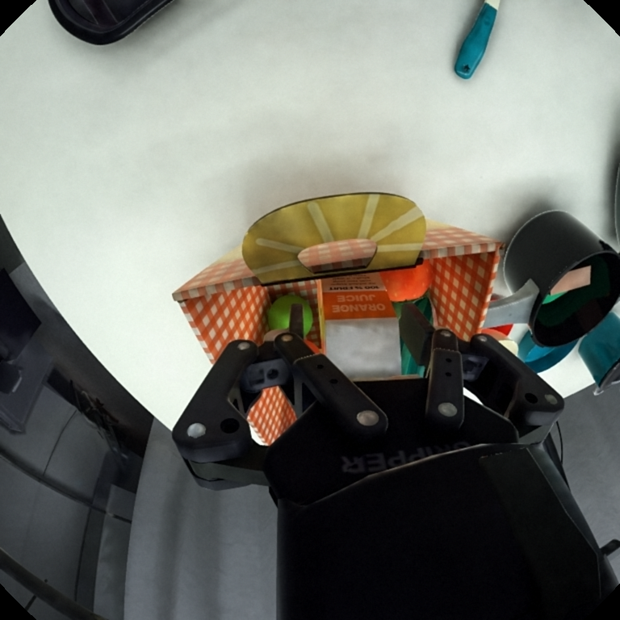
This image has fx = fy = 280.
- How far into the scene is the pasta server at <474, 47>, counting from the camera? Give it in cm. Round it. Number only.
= 11
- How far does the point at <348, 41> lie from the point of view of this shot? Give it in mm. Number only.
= 128
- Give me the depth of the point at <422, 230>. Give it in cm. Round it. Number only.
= 11
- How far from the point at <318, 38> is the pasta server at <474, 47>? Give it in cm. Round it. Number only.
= 11
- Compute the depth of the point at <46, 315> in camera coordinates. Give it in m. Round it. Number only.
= 1.24
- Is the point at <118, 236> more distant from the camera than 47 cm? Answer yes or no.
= no
